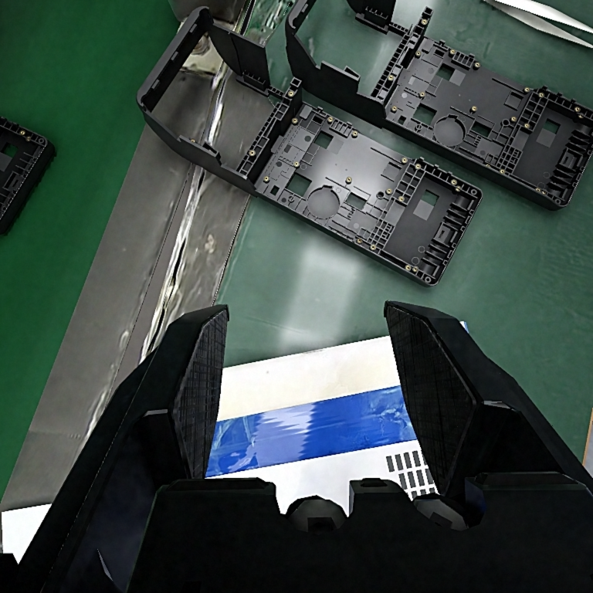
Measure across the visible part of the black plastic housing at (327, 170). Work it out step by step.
Physical size: about 22.1 cm
Edge pixels: (159, 58), (453, 254)
Apparent size = sqrt((453 - 159)^2 + (254 - 58)^2) = 353 px
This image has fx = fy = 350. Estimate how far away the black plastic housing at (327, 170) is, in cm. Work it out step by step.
Distance from the camera = focal length * physical size / apparent size = 350 * 22.1 / 353 = 21.9 cm
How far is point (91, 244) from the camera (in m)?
0.246
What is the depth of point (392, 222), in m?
0.237
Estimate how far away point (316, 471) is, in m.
0.215
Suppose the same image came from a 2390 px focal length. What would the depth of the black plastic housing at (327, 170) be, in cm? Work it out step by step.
Distance from the camera = focal length * physical size / apparent size = 2390 * 22.1 / 353 = 149.6 cm
